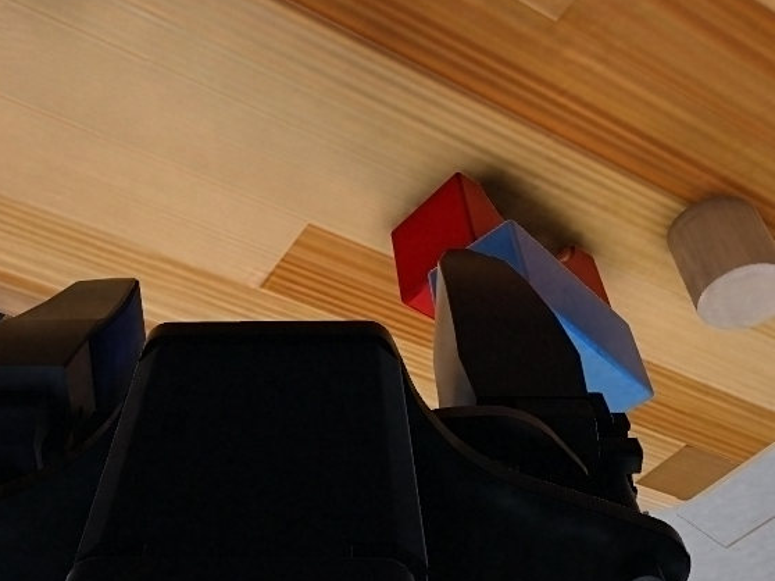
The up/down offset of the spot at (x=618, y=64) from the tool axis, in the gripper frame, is two centimetres up.
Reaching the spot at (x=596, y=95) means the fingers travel eight centimetres right, one centimetre up and ten centimetres forward.
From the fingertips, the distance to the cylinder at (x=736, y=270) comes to fifteen centimetres.
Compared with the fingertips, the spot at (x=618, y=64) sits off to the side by eight centimetres right.
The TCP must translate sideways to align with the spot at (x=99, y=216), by six centimetres left.
